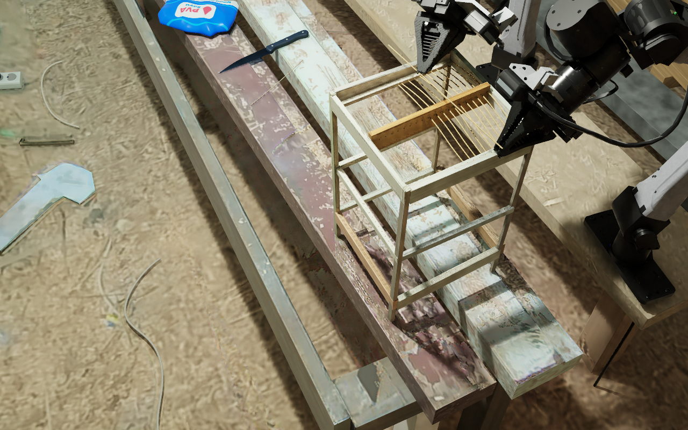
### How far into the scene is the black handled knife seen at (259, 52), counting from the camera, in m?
roughly 1.70 meters

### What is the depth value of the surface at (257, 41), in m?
roughly 2.42 meters

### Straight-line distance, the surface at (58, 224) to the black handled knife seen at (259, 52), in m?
roughly 0.84 meters

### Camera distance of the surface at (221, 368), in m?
roughly 1.82 meters

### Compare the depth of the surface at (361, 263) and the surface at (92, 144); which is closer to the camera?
the surface at (361, 263)

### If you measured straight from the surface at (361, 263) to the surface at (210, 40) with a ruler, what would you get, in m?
roughly 0.71 meters

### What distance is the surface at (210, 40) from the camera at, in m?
roughly 1.73 meters

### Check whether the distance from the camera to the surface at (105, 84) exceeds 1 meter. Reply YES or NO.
YES

